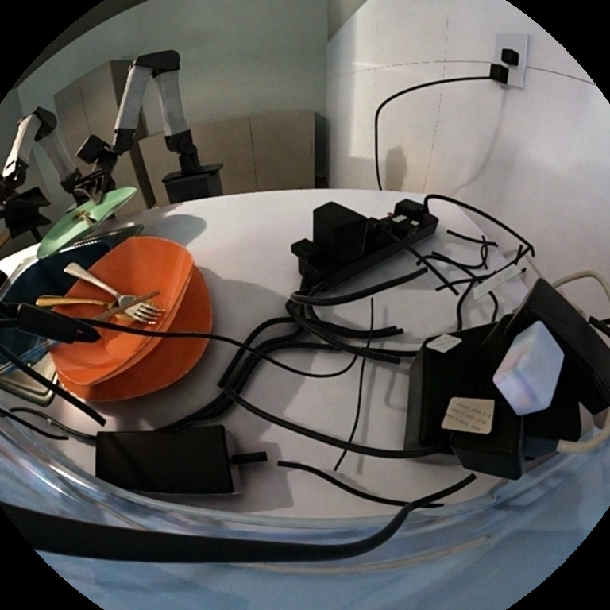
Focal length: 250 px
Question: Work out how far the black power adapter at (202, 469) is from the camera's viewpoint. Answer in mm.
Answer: 149 millimetres

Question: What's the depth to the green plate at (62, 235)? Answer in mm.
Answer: 318 millimetres

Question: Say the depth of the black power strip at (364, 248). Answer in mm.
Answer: 315 millimetres

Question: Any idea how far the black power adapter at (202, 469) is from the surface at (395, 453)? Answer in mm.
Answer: 137 millimetres

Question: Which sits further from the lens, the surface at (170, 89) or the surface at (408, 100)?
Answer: the surface at (408, 100)

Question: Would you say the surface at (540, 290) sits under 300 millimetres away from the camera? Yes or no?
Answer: yes

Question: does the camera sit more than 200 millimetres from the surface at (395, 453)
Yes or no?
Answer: no

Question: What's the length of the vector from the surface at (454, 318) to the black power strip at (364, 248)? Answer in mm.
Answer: 147 millimetres

